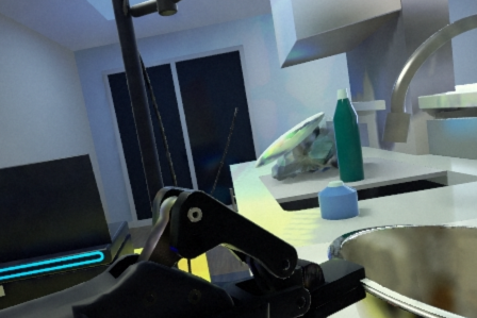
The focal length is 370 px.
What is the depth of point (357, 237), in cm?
26.4
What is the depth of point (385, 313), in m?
0.176
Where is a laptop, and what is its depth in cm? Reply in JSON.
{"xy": [19, 212], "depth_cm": 84.1}
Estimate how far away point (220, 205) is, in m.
0.133
